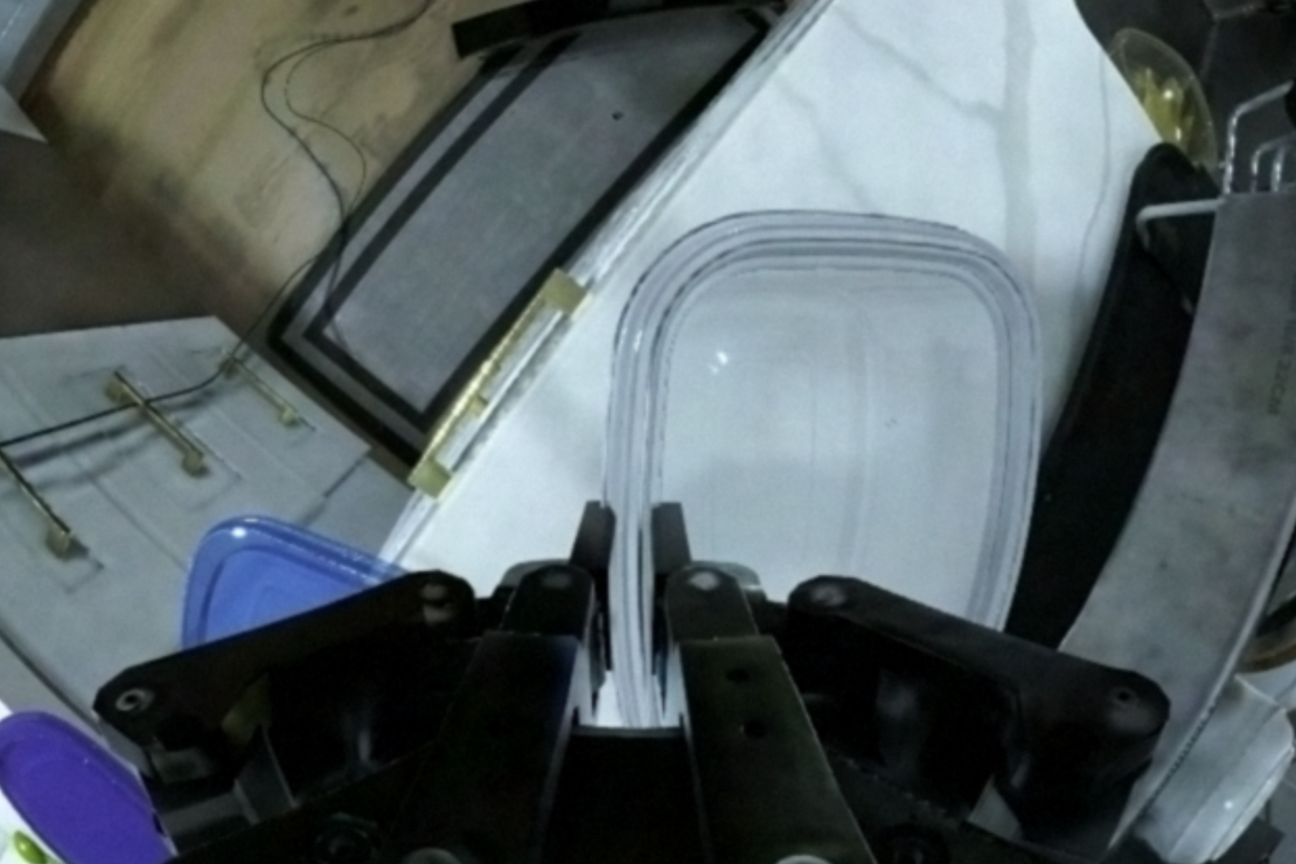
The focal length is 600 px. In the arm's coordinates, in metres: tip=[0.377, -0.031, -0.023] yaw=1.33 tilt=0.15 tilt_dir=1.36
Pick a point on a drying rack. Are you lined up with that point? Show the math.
Drying rack: pixel (1199, 403)
Going straight down, the gripper lands at: (604, 473)
Gap right in the picture: about 0.193 m
Gap up in the picture: about 0.027 m
Picture right, in the arm's axes = (cos(yaw), sin(yaw)) = (cos(1.33), sin(1.33)) = (0.238, 0.971)
Picture up, in the arm's axes = (-sin(yaw), cos(yaw)) = (-0.971, 0.238)
Move = gap right * picture right + gap up * picture up = 0.193 * (0.238, 0.971) + 0.027 * (-0.971, 0.238) = (0.020, 0.194) m
Goal = tip + move = (0.377, -0.031) + (0.020, 0.194) = (0.397, 0.163) m
Length of the move = sqrt(0.020^2 + 0.194^2) = 0.195 m
Lined up (within 0.02 m)? 0.195 >= 0.02, so no
